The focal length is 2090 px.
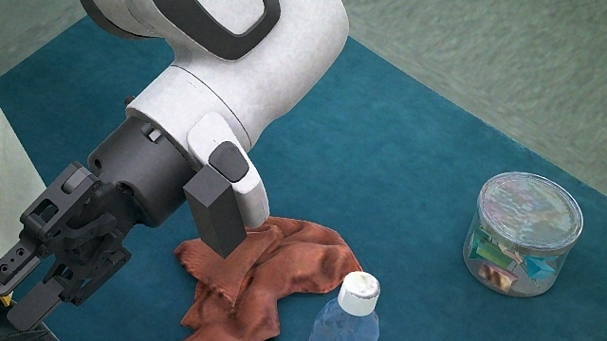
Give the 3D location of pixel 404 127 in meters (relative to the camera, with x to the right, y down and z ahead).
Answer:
(0.102, -0.044, 2.118)

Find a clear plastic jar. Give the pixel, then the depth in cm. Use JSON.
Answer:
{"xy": [513, 274], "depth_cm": 195.1}

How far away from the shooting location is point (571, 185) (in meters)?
2.111

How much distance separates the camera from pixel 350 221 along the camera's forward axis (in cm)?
200.1

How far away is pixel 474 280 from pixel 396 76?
288 mm

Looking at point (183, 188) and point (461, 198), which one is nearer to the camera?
point (183, 188)

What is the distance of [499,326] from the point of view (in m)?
1.943

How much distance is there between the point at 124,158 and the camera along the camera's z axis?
152.7cm

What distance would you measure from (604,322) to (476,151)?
0.789 ft

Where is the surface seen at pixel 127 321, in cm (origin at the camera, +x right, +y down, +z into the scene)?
(-15.5, 13.3, 184.4)

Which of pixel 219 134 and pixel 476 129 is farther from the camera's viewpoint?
pixel 476 129

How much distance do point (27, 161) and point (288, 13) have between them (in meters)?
0.358

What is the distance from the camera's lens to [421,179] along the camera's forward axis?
2066 millimetres

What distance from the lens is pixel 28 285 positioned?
1849 mm

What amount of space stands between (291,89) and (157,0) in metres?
0.127

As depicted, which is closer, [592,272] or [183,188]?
[183,188]

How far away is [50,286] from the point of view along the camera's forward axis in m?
1.566

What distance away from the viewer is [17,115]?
2.004m
